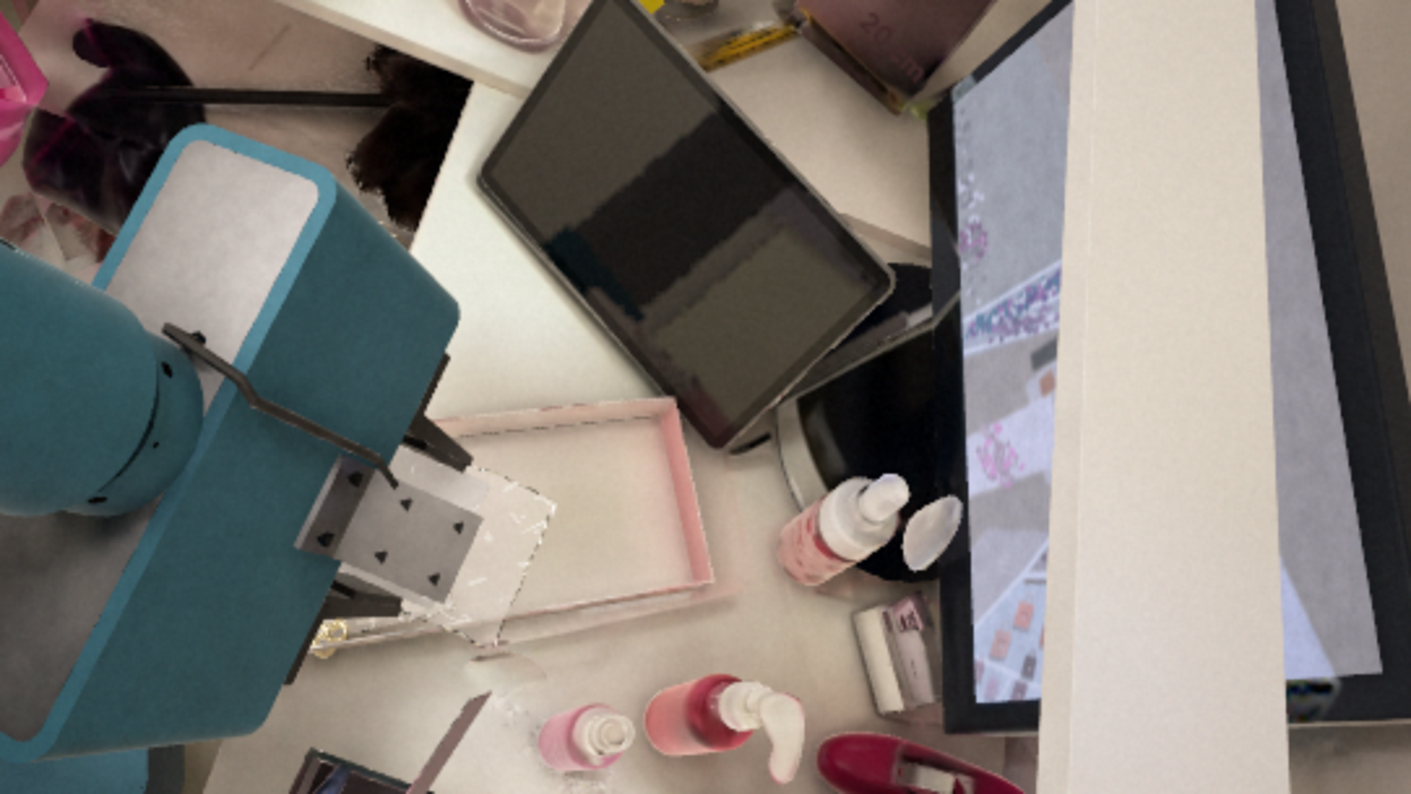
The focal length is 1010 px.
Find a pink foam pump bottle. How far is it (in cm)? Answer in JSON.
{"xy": [816, 566], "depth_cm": 62.4}
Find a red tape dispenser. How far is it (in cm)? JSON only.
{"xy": [883, 784], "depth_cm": 60.6}
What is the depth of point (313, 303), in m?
0.234
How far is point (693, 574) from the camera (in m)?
0.651
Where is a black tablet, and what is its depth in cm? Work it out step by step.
Position in the image: (659, 131)
Edge pixels: (539, 81), (811, 369)
Size in the image = √((811 − 539)² + (369 − 81)²) = 396 px
Physical size ≈ 25.7 cm
Depth = focal length × physical size / size in the image = 1010 × 25.7 / 396 = 65.5 cm
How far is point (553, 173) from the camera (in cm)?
67.2
